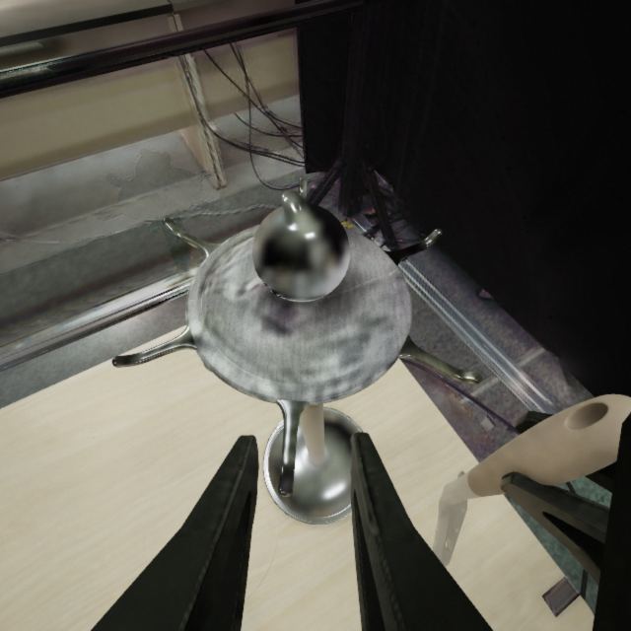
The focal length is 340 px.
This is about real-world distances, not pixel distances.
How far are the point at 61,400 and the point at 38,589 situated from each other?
0.231 metres

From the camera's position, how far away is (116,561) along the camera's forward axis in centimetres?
40.8

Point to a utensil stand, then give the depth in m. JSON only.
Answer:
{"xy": [340, 313], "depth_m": 0.120}

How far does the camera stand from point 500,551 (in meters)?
0.411

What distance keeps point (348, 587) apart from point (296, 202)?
1.503 feet

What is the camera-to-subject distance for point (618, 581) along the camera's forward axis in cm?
1.4

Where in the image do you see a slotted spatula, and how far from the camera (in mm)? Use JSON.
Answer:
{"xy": [584, 425], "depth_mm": 108}

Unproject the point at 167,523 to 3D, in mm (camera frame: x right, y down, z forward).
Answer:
(-187, 261, 429)

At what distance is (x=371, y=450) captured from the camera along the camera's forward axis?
9.5 cm

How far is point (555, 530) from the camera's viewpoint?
132mm

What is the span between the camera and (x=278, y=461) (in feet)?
1.497

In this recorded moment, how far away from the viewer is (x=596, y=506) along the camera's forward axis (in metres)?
0.115

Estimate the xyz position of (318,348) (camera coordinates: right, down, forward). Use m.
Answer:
(0.001, 0.011, 0.114)

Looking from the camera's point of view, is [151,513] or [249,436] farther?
[151,513]

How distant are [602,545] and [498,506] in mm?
366

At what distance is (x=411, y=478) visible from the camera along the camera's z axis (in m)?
0.454

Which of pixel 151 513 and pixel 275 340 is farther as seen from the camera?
pixel 151 513

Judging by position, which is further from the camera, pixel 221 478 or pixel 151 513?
pixel 151 513

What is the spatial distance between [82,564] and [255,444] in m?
0.475
